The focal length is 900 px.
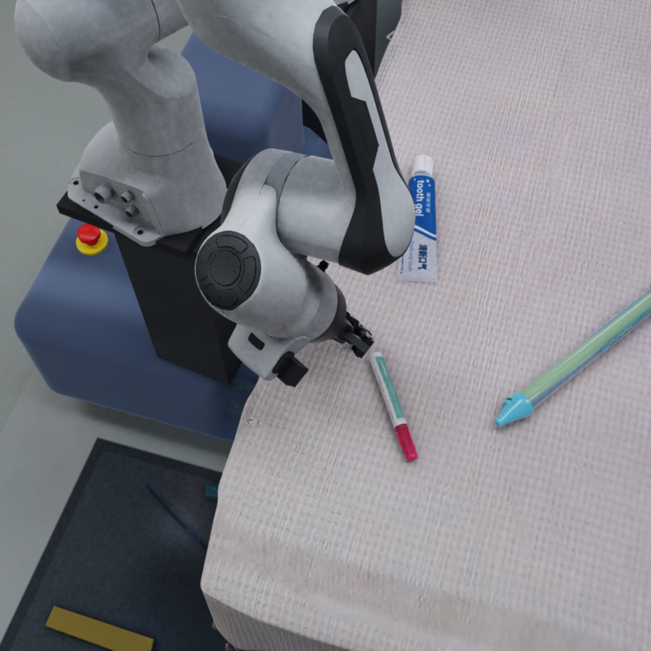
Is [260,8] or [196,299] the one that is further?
[196,299]

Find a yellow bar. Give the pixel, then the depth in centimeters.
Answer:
(60, 619), 165.7 centimeters

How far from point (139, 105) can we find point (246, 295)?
343 millimetres

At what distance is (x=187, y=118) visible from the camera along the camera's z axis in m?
1.08

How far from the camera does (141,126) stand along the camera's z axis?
1.06 metres

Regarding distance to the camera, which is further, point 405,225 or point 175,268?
point 175,268

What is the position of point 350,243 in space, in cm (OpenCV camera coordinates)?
(2.2, -7.5, 82.0)

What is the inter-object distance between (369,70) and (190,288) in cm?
61.8

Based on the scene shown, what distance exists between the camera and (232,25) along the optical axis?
69.5cm

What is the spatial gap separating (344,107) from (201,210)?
1.654 ft

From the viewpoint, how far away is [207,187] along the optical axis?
1.19 metres

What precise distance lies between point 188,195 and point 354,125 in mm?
472

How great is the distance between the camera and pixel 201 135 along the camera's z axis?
1.13 meters

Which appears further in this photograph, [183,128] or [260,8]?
[183,128]

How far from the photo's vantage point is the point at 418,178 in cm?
123.9

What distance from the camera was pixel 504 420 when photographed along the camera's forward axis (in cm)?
105.4

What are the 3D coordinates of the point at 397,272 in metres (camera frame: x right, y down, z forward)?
(0.096, -0.070, 1.189)

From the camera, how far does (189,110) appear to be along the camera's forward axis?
1.08 m
